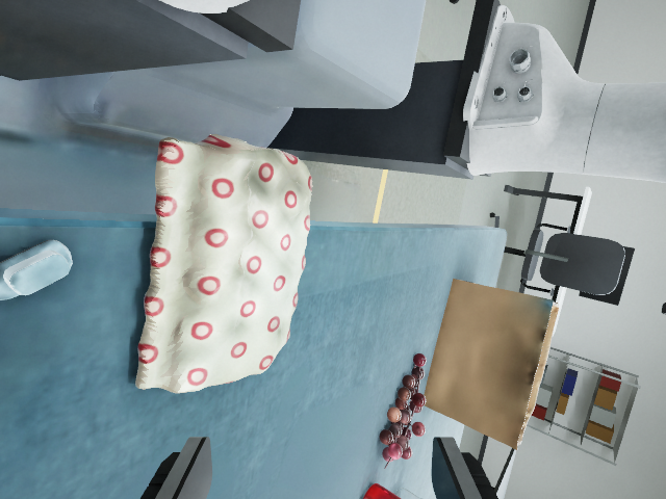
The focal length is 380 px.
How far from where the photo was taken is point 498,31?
50.0cm

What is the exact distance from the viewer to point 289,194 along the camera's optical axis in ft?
0.772

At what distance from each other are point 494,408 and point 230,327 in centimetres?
54.1

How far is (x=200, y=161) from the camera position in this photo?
0.652 ft

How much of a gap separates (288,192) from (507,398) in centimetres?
54.0

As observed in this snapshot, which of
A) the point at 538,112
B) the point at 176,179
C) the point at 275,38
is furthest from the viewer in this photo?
the point at 538,112

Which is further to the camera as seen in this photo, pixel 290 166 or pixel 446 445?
pixel 290 166

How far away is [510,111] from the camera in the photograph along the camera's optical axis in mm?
478

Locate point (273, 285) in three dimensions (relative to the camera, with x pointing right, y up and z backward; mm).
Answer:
(-38, -23, -238)

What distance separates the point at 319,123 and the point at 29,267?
0.554 m

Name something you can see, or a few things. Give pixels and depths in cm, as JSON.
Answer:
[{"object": "red ring patterned packet", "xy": [224, 233], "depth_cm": 20.7}, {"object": "grapes", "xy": [398, 448], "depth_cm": 52.9}, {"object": "cardboard box", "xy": [479, 356], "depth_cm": 62.6}]

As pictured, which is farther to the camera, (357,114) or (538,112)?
(357,114)

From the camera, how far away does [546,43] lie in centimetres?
47.2

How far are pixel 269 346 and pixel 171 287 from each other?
0.076m

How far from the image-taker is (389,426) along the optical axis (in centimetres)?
55.4

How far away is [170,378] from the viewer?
0.697 ft

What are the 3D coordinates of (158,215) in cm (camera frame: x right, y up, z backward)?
(-9.0, 1.7, -19.5)

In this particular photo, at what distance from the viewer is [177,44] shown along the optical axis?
0.742 ft
